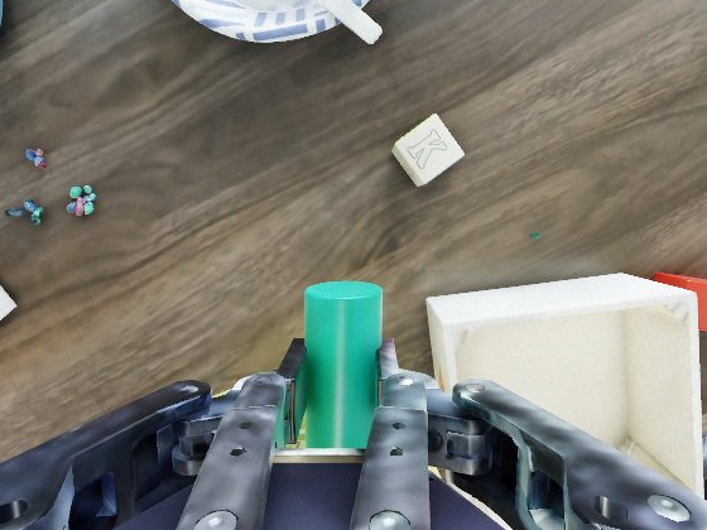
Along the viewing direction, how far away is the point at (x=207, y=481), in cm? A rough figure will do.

Its depth is about 7 centimeters.

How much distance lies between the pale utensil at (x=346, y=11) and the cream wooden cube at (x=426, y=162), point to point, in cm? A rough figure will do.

Straight line: 9 centimeters.

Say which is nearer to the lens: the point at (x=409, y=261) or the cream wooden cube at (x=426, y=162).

The cream wooden cube at (x=426, y=162).

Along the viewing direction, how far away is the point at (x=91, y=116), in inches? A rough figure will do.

It's 10 inches away.

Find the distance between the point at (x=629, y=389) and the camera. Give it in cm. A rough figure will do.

I'd estimate 27 centimeters.

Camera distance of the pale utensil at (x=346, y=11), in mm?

210 millimeters.

